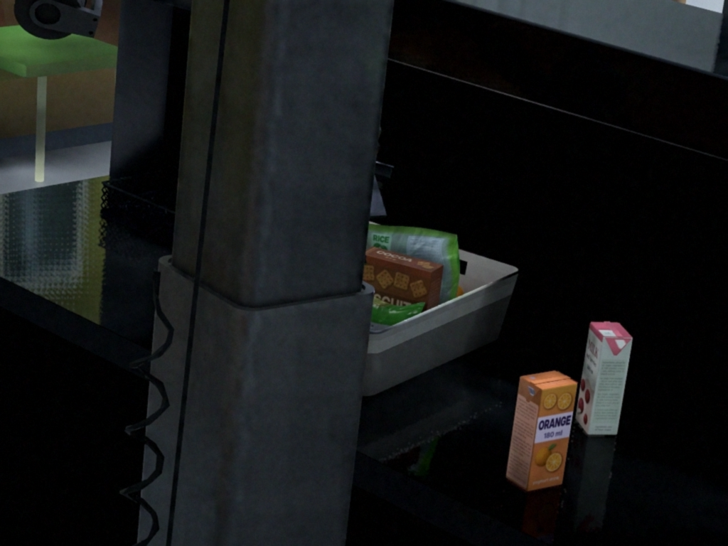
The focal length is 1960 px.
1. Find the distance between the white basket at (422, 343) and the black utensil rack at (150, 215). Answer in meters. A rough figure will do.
0.6
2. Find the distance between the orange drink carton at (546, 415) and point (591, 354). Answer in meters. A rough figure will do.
0.2
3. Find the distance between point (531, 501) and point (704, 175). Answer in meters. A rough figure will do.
0.7
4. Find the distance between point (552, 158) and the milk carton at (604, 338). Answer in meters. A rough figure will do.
0.6
